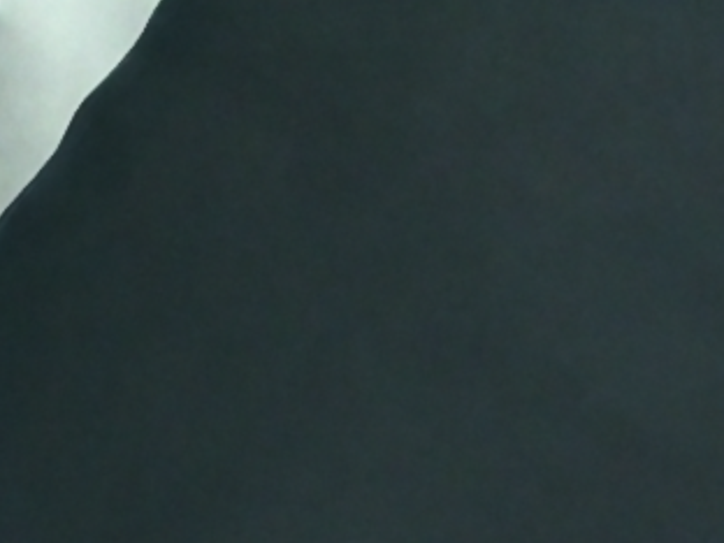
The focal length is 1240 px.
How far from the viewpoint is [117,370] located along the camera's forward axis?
4.62 inches

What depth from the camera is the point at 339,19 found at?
12.3 cm

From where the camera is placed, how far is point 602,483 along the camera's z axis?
0.097 m

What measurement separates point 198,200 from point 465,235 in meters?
0.028

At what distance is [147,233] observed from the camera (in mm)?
122

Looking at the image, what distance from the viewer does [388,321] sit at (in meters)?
0.108

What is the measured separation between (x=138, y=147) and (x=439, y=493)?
0.165ft

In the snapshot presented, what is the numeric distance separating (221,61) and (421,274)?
35mm

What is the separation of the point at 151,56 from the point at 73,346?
35mm

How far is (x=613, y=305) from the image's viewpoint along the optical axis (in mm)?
102

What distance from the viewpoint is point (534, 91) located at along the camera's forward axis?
111 millimetres

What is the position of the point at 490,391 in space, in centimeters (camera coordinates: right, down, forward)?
(1.0, 1.0, 10.2)

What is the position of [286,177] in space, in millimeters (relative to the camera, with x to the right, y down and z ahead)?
(-7, -9, 118)

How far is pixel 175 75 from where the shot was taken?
0.131 meters

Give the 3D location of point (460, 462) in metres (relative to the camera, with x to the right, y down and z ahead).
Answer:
(0.008, 0.015, 0.101)

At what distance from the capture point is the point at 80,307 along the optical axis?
0.402 feet
